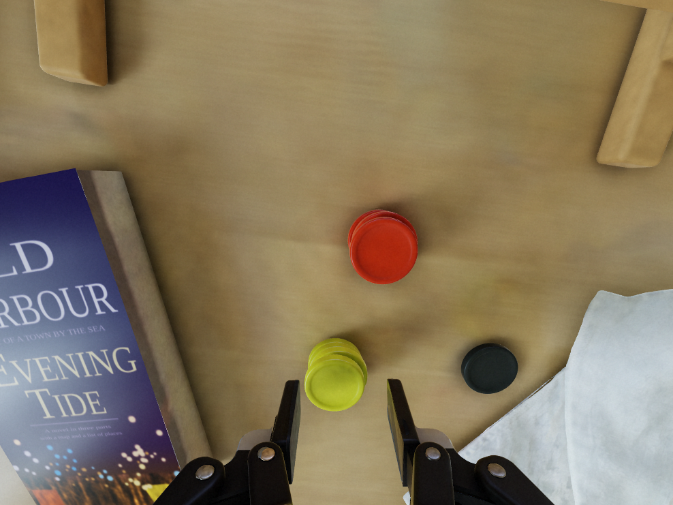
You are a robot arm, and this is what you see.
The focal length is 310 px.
the spot at pixel (308, 155) camera depth - 15.5 centimetres.
depth to the black disc at (481, 366) - 17.8 centimetres.
Distance (the spot at pixel (30, 441), the purple book at (82, 399)) - 4.7 centimetres.
measured depth of the yellow disc at (341, 373) - 15.7 centimetres.
camera-to-purple book at (82, 399) distance - 15.1 centimetres.
the spot at pixel (563, 61) depth - 14.9 centimetres.
camera-to-spot at pixel (321, 269) distance - 16.8 centimetres.
viewer distance to the spot at pixel (580, 18) - 14.5 centimetres.
